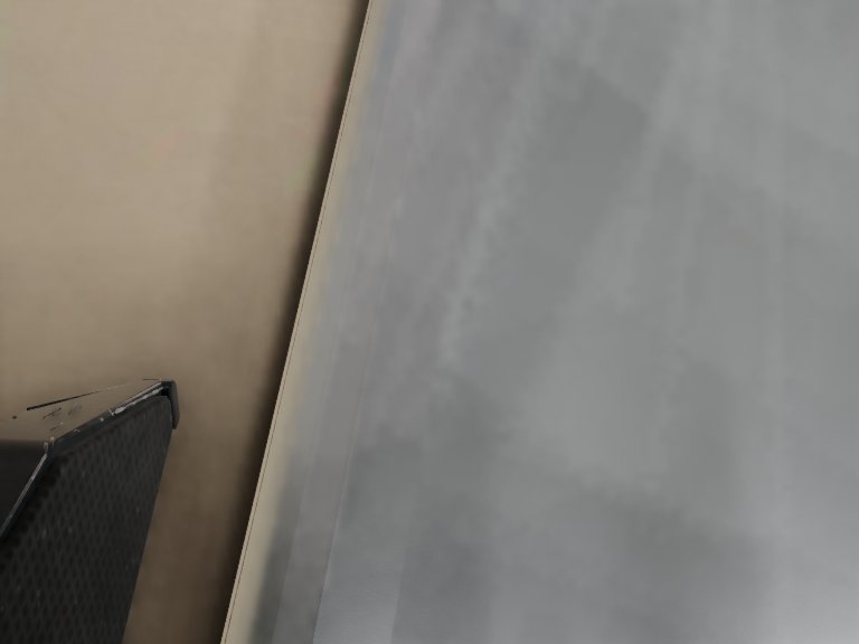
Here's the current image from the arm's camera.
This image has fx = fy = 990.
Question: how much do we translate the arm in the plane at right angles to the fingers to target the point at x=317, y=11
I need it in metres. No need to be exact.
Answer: left: 0.03 and up: 0.03

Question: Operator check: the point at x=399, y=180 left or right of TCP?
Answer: left

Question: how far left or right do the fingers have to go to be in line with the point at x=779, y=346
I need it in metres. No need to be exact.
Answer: right: 0.04

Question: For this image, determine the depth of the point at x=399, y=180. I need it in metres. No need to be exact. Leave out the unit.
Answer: 0.14

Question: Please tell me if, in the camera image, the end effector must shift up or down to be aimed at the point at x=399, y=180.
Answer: up

